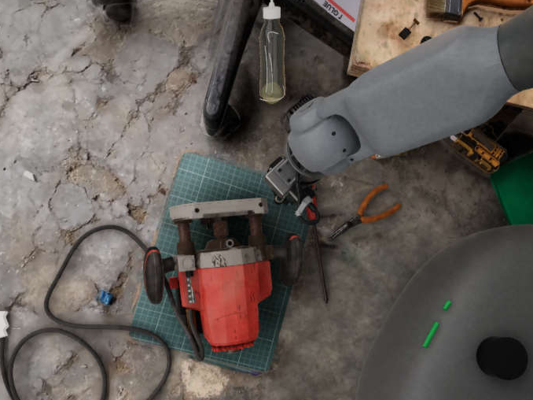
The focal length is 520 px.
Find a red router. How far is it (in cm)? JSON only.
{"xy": [218, 284], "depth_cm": 87.3}
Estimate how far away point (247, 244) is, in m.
1.003
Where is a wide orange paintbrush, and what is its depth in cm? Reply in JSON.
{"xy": [453, 1], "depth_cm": 89.6}
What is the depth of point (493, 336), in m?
0.756
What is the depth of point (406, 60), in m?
0.568
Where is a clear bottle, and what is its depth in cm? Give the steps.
Location: (275, 83)
Edge pixels: (272, 19), (272, 103)
Size in pixels = 103 - 19 = 84 px
Real size ≈ 15.3 cm
Distance = focal length × real size / size in pixels = 520 × 15.3 / 84 = 94.7 cm
